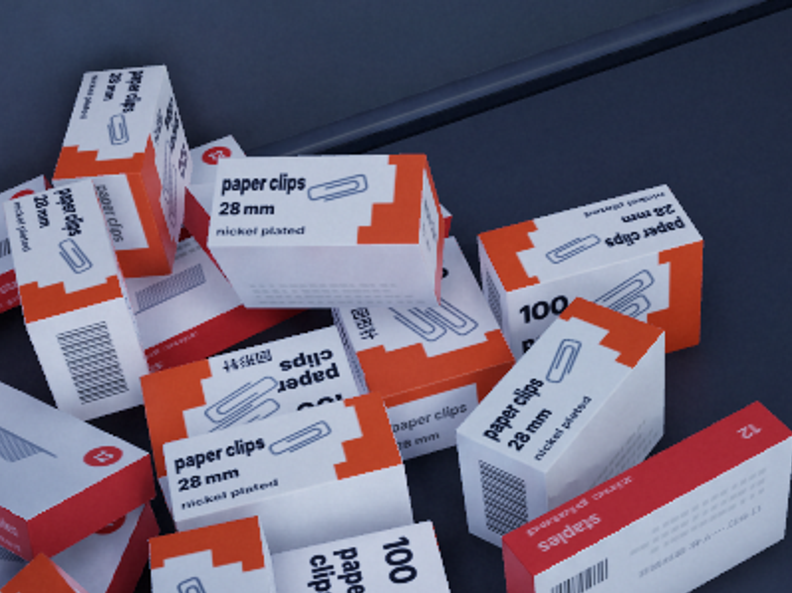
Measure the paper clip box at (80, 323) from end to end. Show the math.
Physical size ≈ 6.2 cm
Edge pixels: (44, 190), (105, 414)
Size in pixels = √((105 - 44)² + (414 - 190)²) = 232 px
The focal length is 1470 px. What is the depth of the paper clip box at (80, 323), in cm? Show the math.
Depth = focal length · physical size / size in pixels = 1470 · 6.2 / 232 = 39.3 cm
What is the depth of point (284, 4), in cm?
44.4
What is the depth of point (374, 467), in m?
0.324
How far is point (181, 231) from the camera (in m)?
0.431
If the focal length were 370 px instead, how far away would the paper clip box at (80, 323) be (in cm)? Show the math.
Depth = focal length · physical size / size in pixels = 370 · 6.2 / 232 = 9.9 cm
